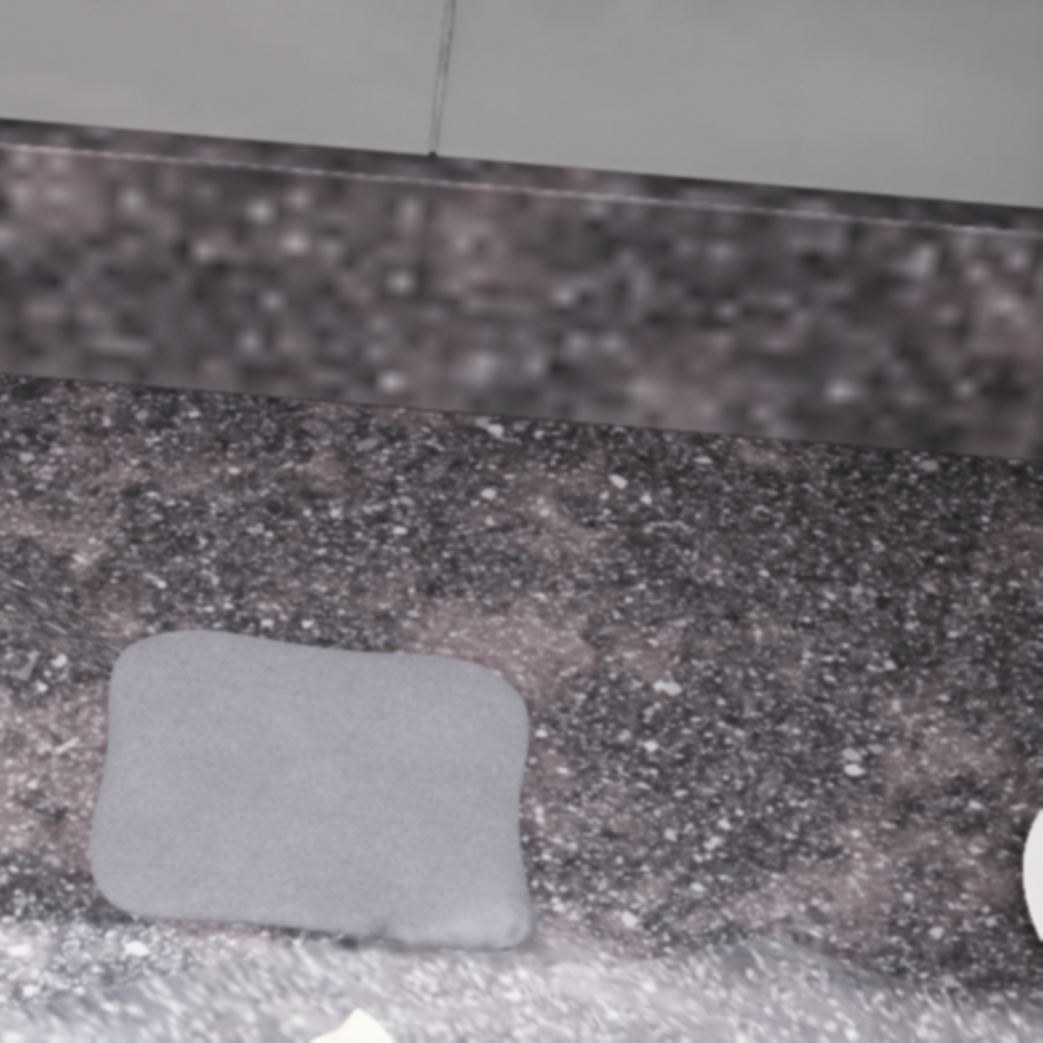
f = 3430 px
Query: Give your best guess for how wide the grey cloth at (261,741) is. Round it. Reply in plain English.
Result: Probably around 13 centimetres.
